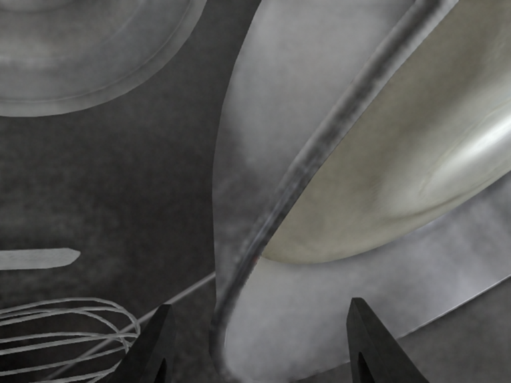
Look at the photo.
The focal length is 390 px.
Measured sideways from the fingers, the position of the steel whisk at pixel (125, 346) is 8.1 centimeters to the left.
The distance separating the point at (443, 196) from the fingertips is 16.3 centimeters.
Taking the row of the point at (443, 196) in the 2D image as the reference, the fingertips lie below it.
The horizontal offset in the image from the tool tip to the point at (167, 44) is 3.1 centimeters to the left.
